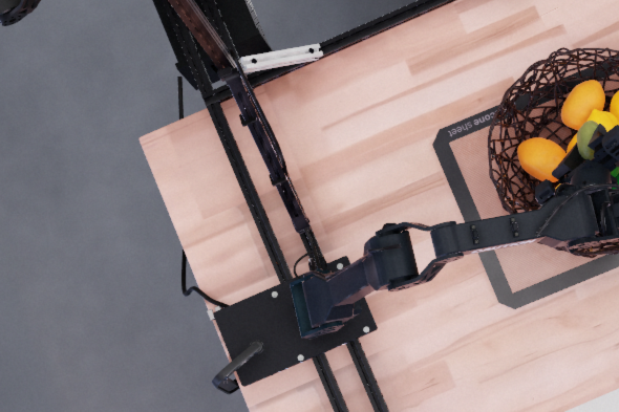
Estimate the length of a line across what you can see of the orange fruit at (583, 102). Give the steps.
Actual size ≈ 7.6 cm
Edge pixels: (562, 120), (602, 87)
Size in pixels = √((602 − 562)² + (120 − 87)²) = 52 px
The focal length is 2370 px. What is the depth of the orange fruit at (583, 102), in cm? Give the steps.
Depth = focal length × actual size ÷ size in pixels = 2370 × 7.6 ÷ 52 = 346.4 cm
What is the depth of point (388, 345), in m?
3.566
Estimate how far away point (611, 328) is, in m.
3.539
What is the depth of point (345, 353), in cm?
357.0
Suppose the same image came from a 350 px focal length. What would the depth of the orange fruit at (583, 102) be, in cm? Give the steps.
Depth = focal length × actual size ÷ size in pixels = 350 × 7.6 ÷ 52 = 51.2 cm
